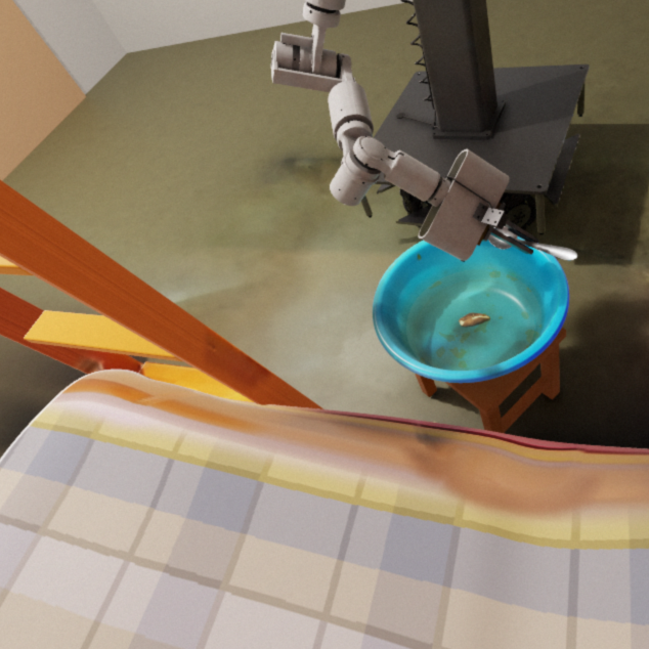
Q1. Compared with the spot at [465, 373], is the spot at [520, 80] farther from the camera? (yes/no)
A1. Yes

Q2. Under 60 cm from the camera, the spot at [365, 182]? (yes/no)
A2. No

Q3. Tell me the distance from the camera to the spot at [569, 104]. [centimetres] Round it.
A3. ~134 cm

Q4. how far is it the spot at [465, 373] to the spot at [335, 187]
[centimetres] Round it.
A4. ~38 cm

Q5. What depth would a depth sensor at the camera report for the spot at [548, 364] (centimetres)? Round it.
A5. ~107 cm

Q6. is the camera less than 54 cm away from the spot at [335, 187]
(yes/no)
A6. No

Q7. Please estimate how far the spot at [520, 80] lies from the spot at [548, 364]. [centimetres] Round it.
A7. ~94 cm

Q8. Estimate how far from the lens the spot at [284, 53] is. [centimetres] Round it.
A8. ~91 cm

